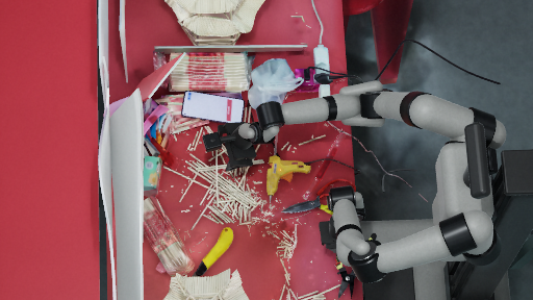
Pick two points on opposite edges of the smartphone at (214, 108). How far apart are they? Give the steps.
True size ≈ 16.7 cm
Edges: (182, 103), (243, 113)
Apparent size = √((243 - 182)² + (113 - 103)²) = 62 px
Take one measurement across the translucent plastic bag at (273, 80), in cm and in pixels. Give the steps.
True size ≈ 14.7 cm
Edges: (249, 103), (289, 67)
Apparent size = √((289 - 249)² + (103 - 67)²) = 54 px
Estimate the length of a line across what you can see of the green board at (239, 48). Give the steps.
True size ≈ 40.2 cm
Edges: (155, 50), (304, 48)
Apparent size = √((304 - 155)² + (50 - 48)²) = 149 px
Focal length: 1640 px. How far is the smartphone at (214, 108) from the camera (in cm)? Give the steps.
Distance from the camera = focal length · true size / apparent size = 1640 · 16.7 / 62 = 441.7 cm
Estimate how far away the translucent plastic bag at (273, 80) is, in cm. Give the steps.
Distance from the camera = focal length · true size / apparent size = 1640 · 14.7 / 54 = 446.4 cm
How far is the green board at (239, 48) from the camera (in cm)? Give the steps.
Distance from the camera = focal length · true size / apparent size = 1640 · 40.2 / 149 = 442.5 cm
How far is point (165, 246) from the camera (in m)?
4.256
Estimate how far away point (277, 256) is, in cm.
429.4
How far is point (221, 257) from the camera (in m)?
4.287
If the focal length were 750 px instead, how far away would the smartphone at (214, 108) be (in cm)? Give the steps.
Distance from the camera = focal length · true size / apparent size = 750 · 16.7 / 62 = 202.0 cm
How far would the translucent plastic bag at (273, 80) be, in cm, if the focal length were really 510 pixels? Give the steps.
Distance from the camera = focal length · true size / apparent size = 510 · 14.7 / 54 = 138.8 cm
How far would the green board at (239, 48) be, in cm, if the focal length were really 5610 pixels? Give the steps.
Distance from the camera = focal length · true size / apparent size = 5610 · 40.2 / 149 = 1513.6 cm
